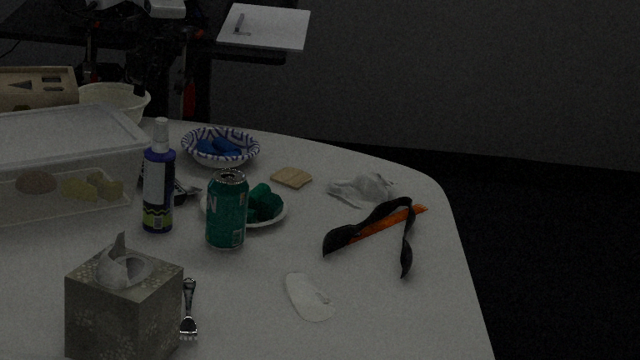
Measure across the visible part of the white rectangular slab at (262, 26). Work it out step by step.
Actual size ~ 18.5 cm
Edges: (223, 23), (306, 31)
Size in the image = sqrt((306 - 223)**2 + (31 - 23)**2) = 83 px
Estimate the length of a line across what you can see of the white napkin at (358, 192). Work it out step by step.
Actual size ~ 7.0 cm
Edges: (352, 204), (369, 171)
Size in the image = sqrt((369 - 352)**2 + (204 - 171)**2) = 37 px
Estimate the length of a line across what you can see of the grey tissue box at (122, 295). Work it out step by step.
Actual size ~ 15.2 cm
Edges: (64, 295), (182, 295)
Size in the image = 182 - 64 = 118 px
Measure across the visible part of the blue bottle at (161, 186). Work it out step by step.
Actual size ~ 4.9 cm
Edges: (143, 186), (174, 187)
Size in the image = sqrt((174 - 143)**2 + (187 - 186)**2) = 31 px
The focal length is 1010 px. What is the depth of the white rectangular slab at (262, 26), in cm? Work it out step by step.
Distance from the camera = focal length * actual size / size in the image = 1010 * 18.5 / 83 = 225.1 cm
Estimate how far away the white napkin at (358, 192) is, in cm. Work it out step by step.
Distance from the camera = focal length * actual size / size in the image = 1010 * 7.0 / 37 = 191.1 cm
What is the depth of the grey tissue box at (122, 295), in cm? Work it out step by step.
Distance from the camera = focal length * actual size / size in the image = 1010 * 15.2 / 118 = 130.1 cm
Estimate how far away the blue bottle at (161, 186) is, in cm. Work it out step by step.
Distance from the camera = focal length * actual size / size in the image = 1010 * 4.9 / 31 = 159.6 cm
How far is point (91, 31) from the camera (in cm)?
210.5
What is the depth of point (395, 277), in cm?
162.0
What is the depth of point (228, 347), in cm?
139.8
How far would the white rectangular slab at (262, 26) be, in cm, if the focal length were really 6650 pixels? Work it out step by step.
Distance from the camera = focal length * actual size / size in the image = 6650 * 18.5 / 83 = 1482.2 cm
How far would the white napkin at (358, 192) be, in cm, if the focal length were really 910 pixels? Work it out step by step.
Distance from the camera = focal length * actual size / size in the image = 910 * 7.0 / 37 = 172.2 cm
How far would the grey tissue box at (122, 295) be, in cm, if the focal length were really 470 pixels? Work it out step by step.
Distance from the camera = focal length * actual size / size in the image = 470 * 15.2 / 118 = 60.5 cm
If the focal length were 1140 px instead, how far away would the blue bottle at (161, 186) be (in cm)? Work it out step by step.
Distance from the camera = focal length * actual size / size in the image = 1140 * 4.9 / 31 = 180.2 cm
